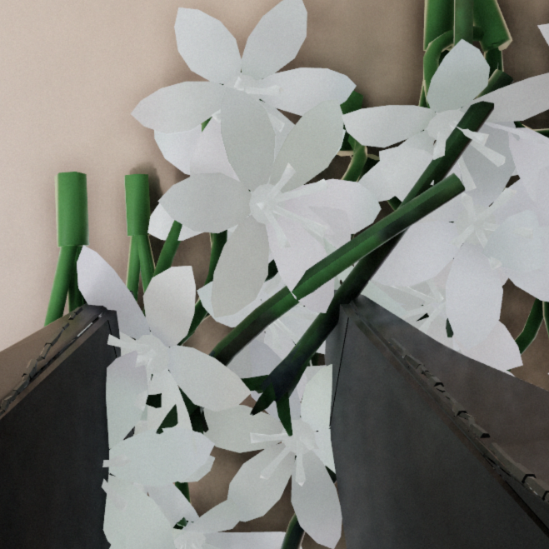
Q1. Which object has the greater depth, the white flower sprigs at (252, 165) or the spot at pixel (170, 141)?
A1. spot at pixel (170, 141)

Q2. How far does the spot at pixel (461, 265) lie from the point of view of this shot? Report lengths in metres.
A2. 0.097

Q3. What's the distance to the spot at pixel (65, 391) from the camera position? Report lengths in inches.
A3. 2.8

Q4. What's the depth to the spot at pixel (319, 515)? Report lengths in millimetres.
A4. 104

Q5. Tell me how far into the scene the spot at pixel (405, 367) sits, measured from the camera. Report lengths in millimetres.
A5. 66

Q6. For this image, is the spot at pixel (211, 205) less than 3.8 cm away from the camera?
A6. no

